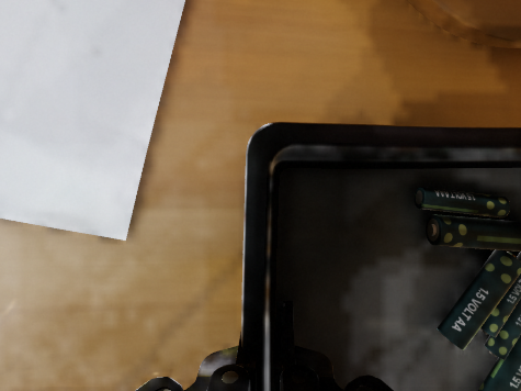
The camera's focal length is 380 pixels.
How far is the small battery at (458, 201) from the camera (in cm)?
17.4
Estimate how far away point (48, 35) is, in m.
0.176
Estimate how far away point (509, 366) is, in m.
0.183
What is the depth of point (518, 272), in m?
0.177
